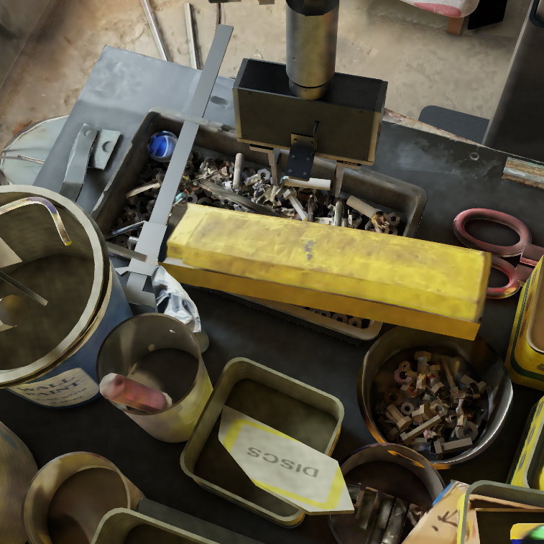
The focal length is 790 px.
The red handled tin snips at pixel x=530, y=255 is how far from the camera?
91.5 cm.
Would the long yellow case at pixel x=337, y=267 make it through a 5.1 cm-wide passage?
No
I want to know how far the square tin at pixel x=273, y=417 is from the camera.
Approximately 85.5 cm.
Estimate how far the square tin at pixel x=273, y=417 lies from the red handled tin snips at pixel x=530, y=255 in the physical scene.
Somewhere around 35.3 cm.
